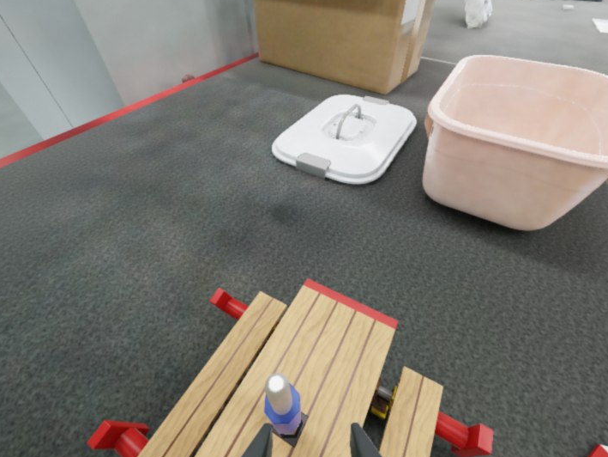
Depth check: which is nearer the camera, the pole @ [289, 415] or the white lid @ [355, 125]?
Answer: The pole
What's the camera depth reading for the white sack @ [474, 0]? A rough figure will do.
Answer: 46 inches
Figure out whether the pink plastic box @ [510, 149] or the red t-shaped bar @ [454, 433] is nearer the camera.
Answer: The red t-shaped bar
How far apart, point to point, are the white sack @ [474, 0] and the spot at [387, 136]? A rough figure will do.
Answer: 46 inches
Looking at this photo, what's the depth of the spot at [456, 31]? A rough figure will do.
Answer: 45 inches
What's the camera depth reading for the bench @ [402, 433]? A rough figure will do.
Answer: 8 inches
Between the white lid @ [355, 125] and the bench @ [402, 433], how far is it? A rough figure will do.
Answer: 20 inches
In this picture, how far from the camera is the spot at [127, 253]? A rough figure will do.
Answer: 15 inches
